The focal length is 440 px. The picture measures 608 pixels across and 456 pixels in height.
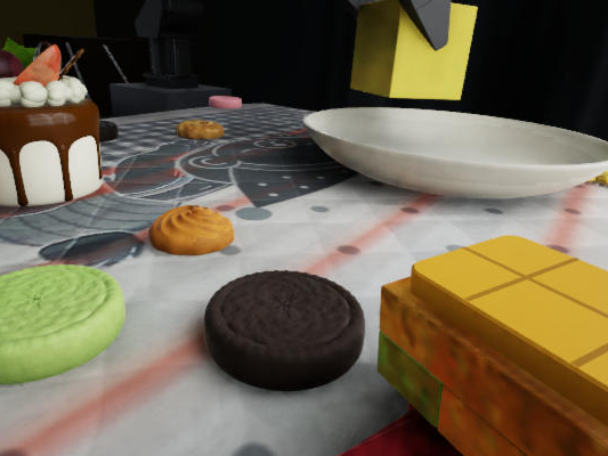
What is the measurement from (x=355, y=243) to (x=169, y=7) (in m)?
0.608

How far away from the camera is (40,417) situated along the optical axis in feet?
0.298

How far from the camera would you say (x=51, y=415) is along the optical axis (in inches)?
3.61

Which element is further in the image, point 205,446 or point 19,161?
point 19,161

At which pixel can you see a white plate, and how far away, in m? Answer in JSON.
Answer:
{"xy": [374, 137], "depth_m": 0.360}

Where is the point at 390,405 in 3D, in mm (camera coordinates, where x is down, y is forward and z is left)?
(40, 101, -20)

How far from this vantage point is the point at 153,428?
0.091 metres

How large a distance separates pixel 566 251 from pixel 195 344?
6.27 inches

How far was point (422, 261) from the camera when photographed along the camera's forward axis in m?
0.076

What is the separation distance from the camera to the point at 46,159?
19.4 cm

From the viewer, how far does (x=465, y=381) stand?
63 millimetres

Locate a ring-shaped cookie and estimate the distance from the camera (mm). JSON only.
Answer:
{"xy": [210, 130], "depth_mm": 355}

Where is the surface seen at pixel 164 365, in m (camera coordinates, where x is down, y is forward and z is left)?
(0.034, 0.108, 0.034)

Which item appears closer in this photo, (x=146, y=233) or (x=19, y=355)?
(x=19, y=355)

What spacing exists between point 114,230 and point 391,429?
0.465 ft

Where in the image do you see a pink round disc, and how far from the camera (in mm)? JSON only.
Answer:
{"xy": [229, 103], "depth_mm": 519}

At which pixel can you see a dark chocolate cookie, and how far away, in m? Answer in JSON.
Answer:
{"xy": [329, 331], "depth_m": 0.108}

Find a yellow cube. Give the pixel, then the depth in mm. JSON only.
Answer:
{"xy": [392, 59], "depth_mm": 287}

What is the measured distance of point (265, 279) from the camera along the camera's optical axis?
13.0cm

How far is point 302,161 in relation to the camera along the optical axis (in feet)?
1.008

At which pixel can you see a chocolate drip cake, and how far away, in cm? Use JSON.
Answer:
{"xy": [10, 120], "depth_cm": 18.2}

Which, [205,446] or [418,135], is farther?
[418,135]

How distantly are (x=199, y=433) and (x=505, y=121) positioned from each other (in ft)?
1.152
